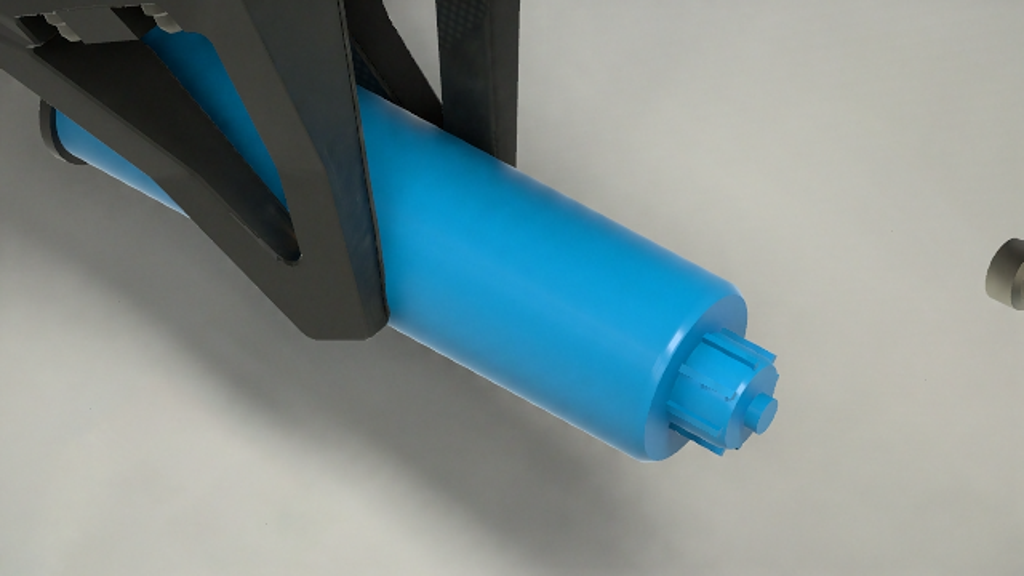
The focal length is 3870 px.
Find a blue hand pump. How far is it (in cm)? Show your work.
Pixel: (512, 269)
Opposite edges: (494, 383), (588, 206)
Size in pixels = sqrt((588 - 494)^2 + (383 - 206)^2) = 200 px
Actual size: about 2.9 cm
Depth = focal length * actual size / size in pixels = 3870 * 2.9 / 200 = 56.1 cm
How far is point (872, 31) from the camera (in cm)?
67.4
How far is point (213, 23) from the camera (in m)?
0.527
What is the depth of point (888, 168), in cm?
66.3
